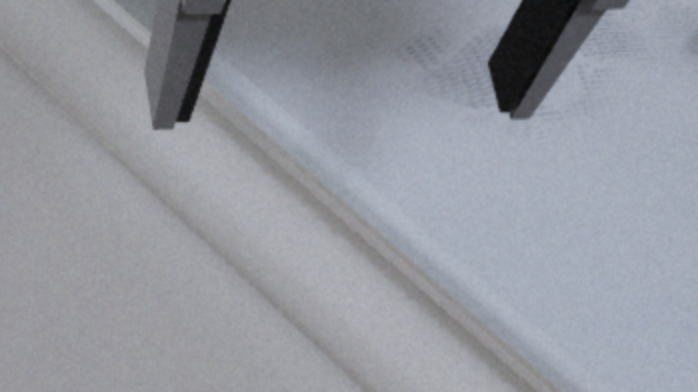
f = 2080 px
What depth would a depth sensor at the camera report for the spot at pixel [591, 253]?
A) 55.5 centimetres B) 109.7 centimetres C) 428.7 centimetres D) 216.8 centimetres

A

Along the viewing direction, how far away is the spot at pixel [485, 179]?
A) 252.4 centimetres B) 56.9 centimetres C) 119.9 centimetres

B

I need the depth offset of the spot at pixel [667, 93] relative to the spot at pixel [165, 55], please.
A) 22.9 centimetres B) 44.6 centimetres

A

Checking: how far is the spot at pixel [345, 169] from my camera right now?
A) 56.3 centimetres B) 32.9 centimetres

A

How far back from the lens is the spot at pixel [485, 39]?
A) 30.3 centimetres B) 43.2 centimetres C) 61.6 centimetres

C

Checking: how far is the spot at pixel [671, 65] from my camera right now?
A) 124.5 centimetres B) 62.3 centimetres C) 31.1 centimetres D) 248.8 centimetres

B

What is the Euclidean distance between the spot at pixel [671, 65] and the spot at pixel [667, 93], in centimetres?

1.4 centimetres

